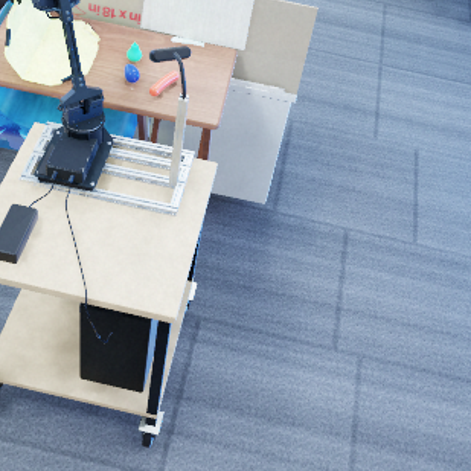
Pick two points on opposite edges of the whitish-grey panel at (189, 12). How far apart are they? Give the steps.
Physical span ≈ 30.4 cm
Endpoints: (143, 4), (248, 24)
Span in pixels = √((248 − 143)² + (24 − 4)²) = 107 px
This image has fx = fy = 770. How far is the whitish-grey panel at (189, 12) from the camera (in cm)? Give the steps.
Depth = focal length × physical span / span in pixels = 770 × 30.4 / 107 = 218.8 cm
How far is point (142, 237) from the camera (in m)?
1.76
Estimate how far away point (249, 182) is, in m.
2.58
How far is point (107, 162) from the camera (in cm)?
191.1
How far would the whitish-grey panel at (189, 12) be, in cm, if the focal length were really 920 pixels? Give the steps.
Depth = focal length × physical span / span in pixels = 920 × 30.4 / 107 = 261.4 cm
